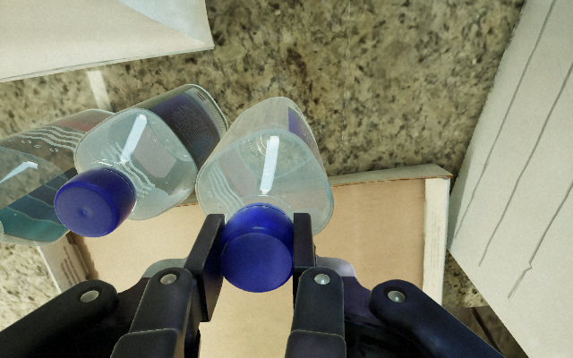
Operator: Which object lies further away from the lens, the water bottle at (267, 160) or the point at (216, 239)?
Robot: The water bottle at (267, 160)
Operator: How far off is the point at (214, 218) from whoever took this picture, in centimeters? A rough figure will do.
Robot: 12 cm
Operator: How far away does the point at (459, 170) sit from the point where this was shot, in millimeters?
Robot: 331 mm
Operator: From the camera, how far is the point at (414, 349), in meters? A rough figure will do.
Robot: 0.09 m
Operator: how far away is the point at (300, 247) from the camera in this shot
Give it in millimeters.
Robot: 106 mm
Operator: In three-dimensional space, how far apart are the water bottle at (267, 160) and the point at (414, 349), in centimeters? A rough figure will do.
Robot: 9 cm
